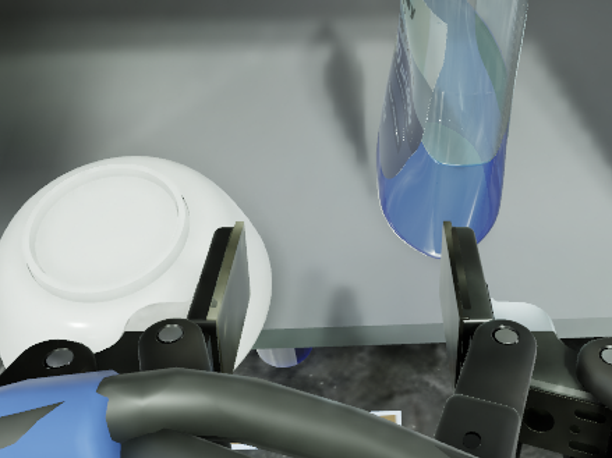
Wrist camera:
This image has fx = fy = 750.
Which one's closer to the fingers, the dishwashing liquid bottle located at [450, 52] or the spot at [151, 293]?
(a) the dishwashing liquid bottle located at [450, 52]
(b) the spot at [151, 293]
a

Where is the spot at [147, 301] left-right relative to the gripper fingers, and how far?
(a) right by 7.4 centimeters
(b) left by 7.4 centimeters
b

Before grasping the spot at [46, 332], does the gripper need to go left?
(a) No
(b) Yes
b

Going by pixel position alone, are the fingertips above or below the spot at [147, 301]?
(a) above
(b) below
a

